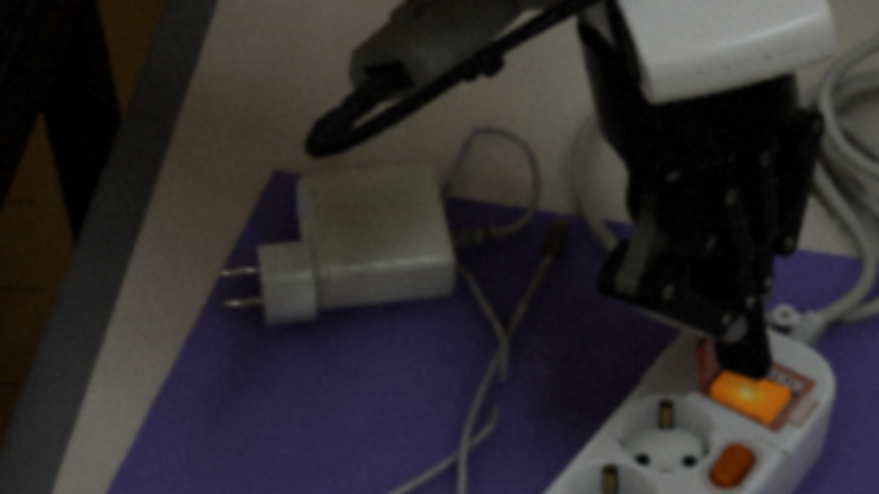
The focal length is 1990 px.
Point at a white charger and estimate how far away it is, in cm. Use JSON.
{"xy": [405, 229], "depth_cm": 91.9}
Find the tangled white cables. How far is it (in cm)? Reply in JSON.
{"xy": [822, 94], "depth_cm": 94.3}
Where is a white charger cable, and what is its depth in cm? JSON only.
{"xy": [558, 226], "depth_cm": 94.3}
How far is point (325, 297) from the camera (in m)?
0.907
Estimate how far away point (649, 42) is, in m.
0.634
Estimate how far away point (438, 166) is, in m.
0.996
